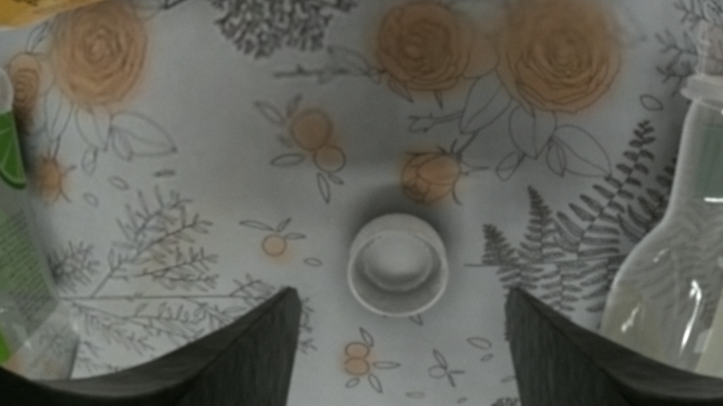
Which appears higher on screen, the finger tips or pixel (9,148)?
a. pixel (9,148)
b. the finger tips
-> a. pixel (9,148)
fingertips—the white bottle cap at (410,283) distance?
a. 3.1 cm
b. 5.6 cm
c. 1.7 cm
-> a. 3.1 cm
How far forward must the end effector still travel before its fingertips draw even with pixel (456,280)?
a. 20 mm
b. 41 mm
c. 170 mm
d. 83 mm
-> a. 20 mm
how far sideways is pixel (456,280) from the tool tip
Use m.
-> 0.019 m to the right.
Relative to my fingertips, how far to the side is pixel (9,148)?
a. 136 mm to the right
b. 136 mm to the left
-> b. 136 mm to the left
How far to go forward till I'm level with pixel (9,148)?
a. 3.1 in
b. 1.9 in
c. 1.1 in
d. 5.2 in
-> c. 1.1 in
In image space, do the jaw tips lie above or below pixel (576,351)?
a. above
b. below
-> a. above
